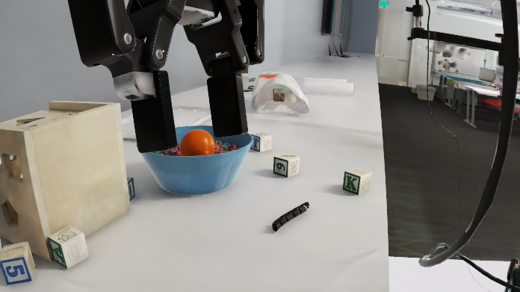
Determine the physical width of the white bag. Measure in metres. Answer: The white bag: about 0.150 m.
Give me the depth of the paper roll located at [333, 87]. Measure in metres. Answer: Approximately 1.489 m.
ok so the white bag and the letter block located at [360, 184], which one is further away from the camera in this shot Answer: The white bag lies farther out.
